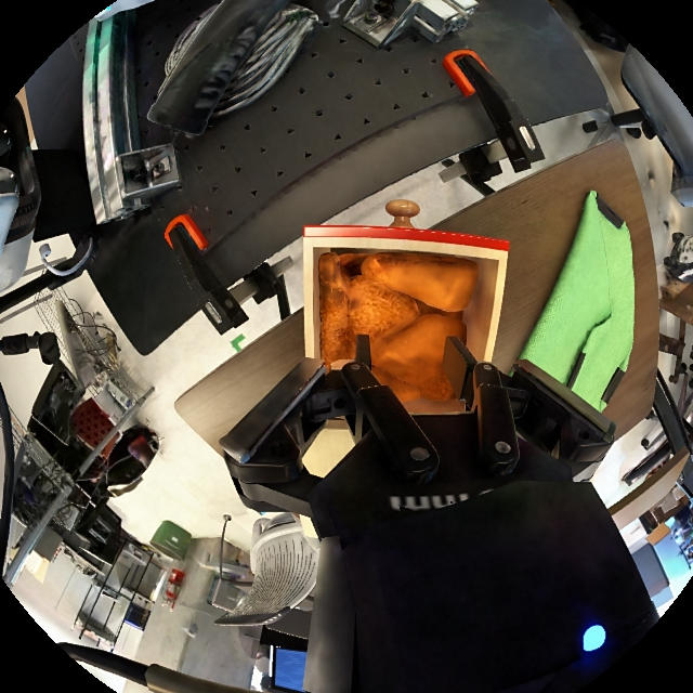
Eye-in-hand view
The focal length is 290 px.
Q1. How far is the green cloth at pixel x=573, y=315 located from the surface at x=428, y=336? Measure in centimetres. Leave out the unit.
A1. 19.0

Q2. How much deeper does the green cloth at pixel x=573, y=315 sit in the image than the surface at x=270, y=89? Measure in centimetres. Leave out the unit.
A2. 8.0

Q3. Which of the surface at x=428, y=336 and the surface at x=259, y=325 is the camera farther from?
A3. surface at x=259, y=325

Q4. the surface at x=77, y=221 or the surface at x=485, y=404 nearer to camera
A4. surface at x=485, y=404

